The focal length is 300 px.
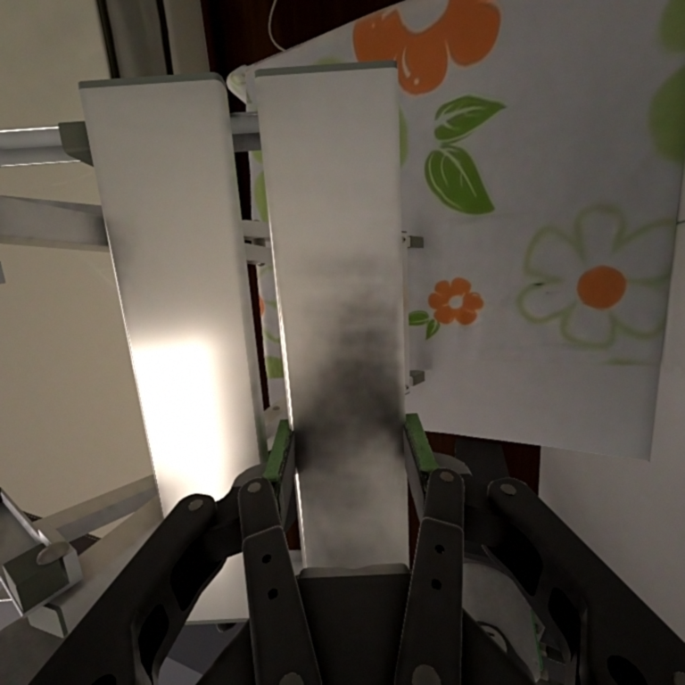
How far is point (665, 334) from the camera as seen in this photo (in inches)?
14.44

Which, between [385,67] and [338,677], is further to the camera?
[385,67]

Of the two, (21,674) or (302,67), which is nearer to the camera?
(302,67)

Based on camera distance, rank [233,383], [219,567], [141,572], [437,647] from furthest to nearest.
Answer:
1. [233,383]
2. [219,567]
3. [141,572]
4. [437,647]

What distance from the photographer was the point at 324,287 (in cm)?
13.0

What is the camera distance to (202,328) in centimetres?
13.3

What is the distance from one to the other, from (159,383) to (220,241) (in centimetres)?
6.9

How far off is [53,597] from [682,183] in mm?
604

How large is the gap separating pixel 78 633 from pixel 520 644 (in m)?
0.594

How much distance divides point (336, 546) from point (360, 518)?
2.0cm

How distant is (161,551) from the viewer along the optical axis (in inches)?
3.47

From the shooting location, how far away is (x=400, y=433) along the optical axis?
0.467 ft

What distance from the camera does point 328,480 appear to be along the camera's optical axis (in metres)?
0.147

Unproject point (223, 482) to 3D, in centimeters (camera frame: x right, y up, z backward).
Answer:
(-5.7, -6.7, -14.7)

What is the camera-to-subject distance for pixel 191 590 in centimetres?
9.9

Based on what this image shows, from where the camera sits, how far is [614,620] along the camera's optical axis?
0.219 feet

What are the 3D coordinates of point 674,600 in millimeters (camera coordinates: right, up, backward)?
(385, -300, -353)

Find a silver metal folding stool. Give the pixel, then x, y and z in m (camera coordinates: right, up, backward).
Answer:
[354, 199], at (0.005, 0.058, -0.123)
